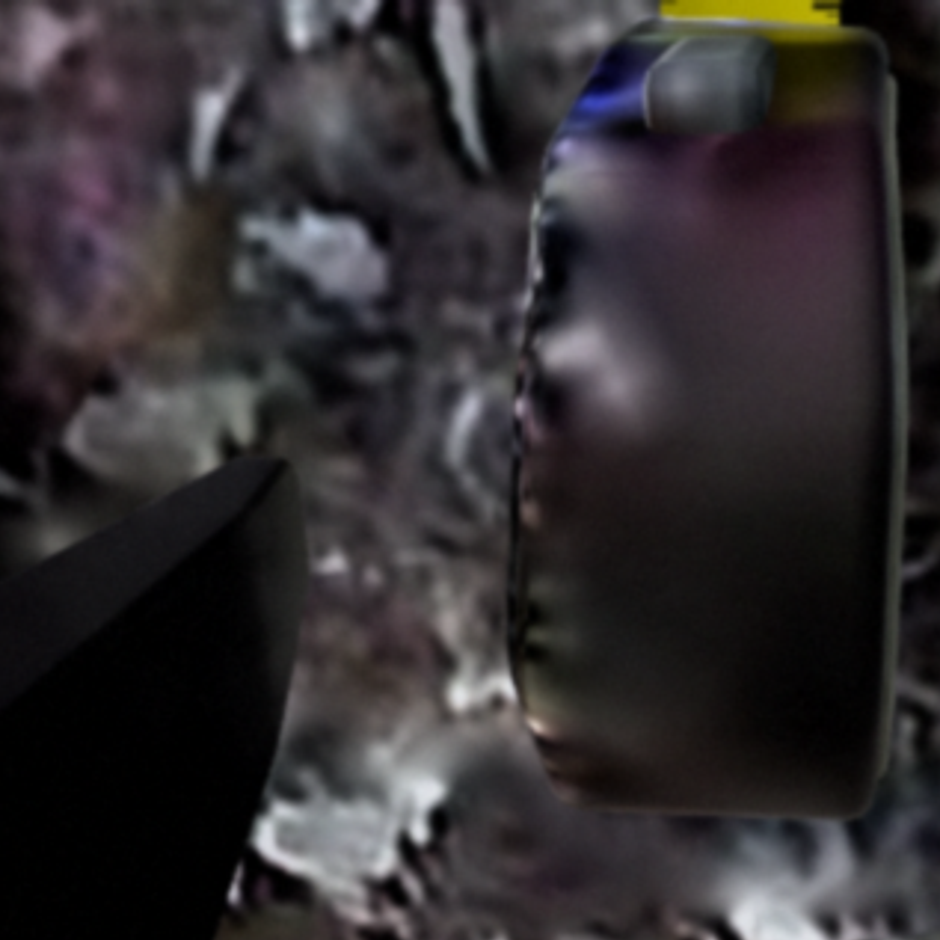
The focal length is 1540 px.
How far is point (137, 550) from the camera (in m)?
0.091
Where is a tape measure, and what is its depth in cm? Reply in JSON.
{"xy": [653, 395], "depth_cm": 11.7}
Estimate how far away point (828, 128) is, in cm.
12.6
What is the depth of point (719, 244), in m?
0.122
